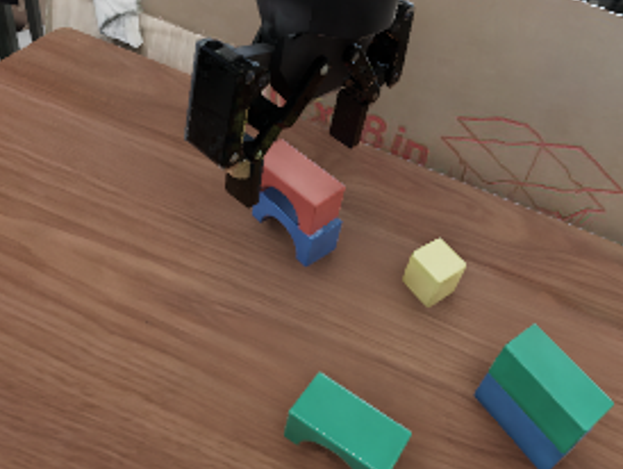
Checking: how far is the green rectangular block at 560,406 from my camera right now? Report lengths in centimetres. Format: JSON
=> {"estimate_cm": 31.6}
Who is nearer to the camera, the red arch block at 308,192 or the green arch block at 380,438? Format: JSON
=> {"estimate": "green arch block"}
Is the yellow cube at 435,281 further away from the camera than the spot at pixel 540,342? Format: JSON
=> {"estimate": true}
